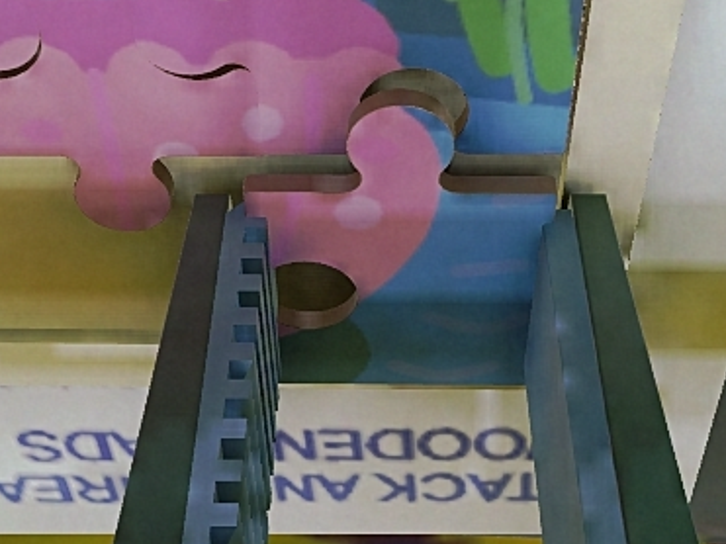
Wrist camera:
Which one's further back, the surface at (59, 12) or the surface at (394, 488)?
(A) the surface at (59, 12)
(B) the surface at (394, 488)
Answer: (B) the surface at (394, 488)
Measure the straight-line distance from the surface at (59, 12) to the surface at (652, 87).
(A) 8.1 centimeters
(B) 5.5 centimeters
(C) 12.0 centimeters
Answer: (B) 5.5 centimeters
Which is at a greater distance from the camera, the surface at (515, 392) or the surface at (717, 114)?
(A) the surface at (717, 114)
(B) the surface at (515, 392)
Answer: (B) the surface at (515, 392)
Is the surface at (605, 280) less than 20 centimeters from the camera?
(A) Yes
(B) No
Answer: (A) Yes
